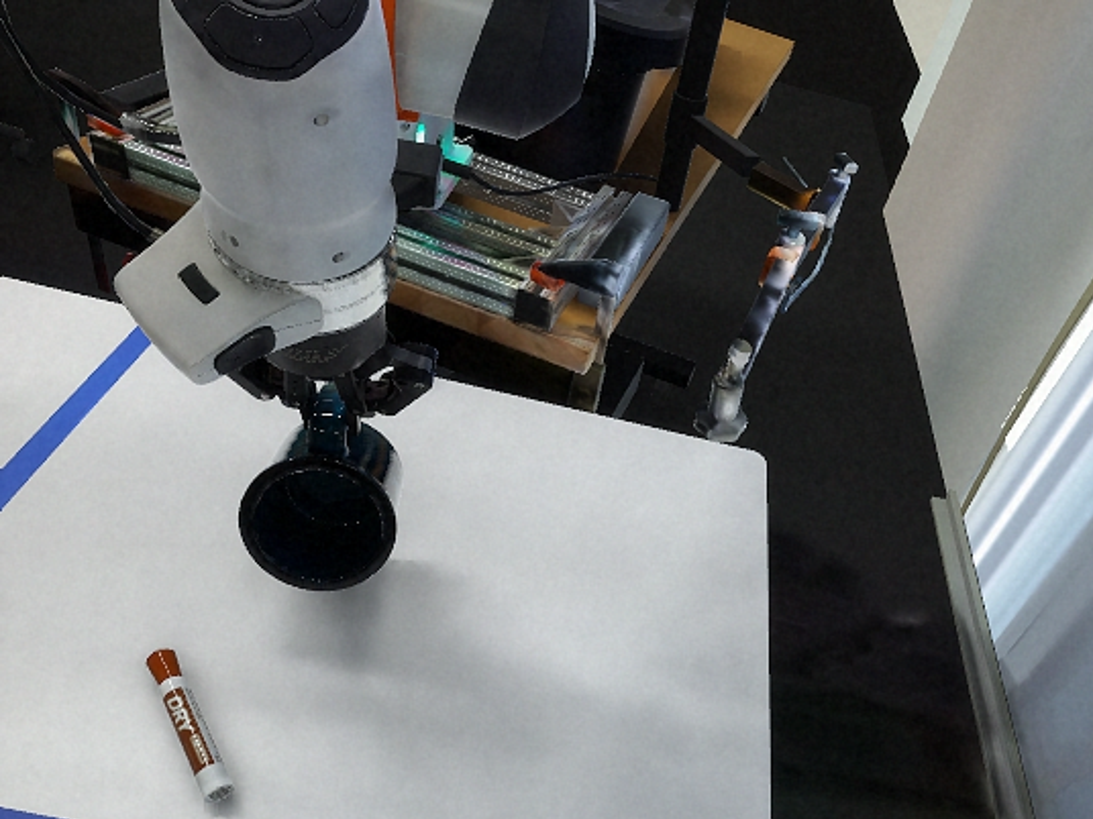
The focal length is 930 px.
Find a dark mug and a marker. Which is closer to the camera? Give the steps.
Dark mug: at (321, 540), depth ≈ 70.0 cm
Marker: at (184, 722), depth ≈ 59.9 cm
Compare the depths: 59.9 < 70.0
Closer: marker
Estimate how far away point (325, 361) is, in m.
0.508
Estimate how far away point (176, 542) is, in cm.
72.0
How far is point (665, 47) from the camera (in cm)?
103.3
